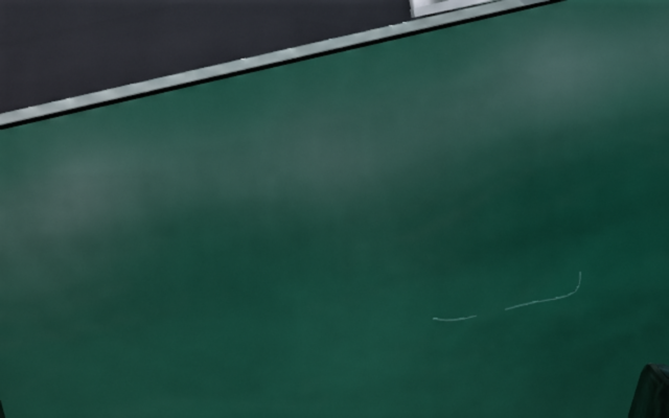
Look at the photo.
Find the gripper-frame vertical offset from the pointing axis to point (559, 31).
Approximately 1.9 cm up.
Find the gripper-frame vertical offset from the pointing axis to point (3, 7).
Approximately 3.1 cm up.
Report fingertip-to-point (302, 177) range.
Roughly 11.8 cm.
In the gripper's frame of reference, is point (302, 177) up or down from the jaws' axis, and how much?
You'd move 1.9 cm down.
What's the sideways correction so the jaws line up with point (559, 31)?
That's 7.7 cm to the right.
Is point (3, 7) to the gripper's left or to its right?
Hmm, left.
